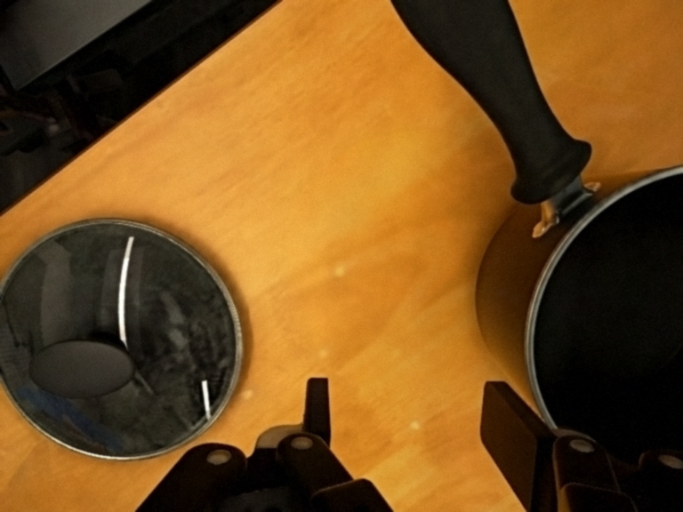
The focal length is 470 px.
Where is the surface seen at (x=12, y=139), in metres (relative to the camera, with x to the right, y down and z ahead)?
(-0.641, -0.228, 0.920)

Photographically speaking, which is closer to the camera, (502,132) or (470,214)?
(502,132)

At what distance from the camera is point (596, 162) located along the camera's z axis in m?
0.313

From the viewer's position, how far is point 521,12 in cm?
29.9

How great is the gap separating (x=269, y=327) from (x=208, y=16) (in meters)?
0.785

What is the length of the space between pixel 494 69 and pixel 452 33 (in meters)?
0.023

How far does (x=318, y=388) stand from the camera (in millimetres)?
143

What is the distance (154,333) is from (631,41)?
357mm

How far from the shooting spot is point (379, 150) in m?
0.311

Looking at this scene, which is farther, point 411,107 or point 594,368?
point 594,368

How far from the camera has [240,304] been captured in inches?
12.79

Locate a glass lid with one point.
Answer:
[152, 357]

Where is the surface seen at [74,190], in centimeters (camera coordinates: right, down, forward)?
(-17.8, -4.3, 31.4)

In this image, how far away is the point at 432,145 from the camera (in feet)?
1.019

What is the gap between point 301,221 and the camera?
1.041 ft

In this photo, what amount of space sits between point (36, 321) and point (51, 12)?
0.196 meters

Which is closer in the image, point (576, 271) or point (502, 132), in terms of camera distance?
point (502, 132)

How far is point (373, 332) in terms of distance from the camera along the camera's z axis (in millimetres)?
328
